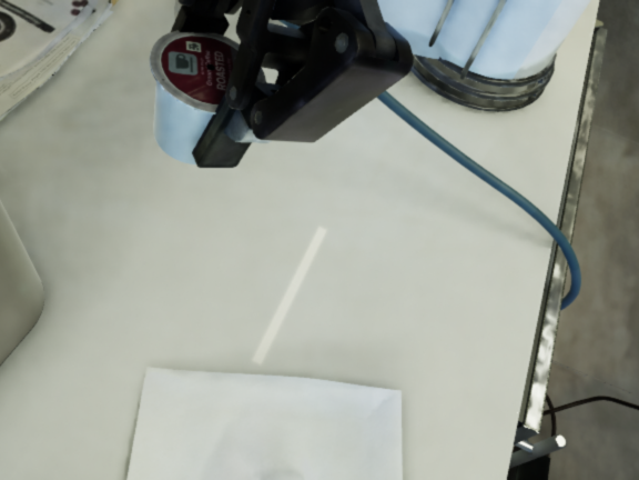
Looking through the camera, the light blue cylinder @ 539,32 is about 50.3 cm away.
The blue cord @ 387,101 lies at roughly 43.7 cm from the camera.
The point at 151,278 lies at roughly 41.2 cm from the camera.
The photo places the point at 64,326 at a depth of 38.2 cm.
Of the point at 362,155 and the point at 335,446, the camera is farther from the point at 362,155.
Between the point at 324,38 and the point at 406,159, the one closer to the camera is the point at 324,38.
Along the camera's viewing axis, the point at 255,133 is 20.8 cm out.
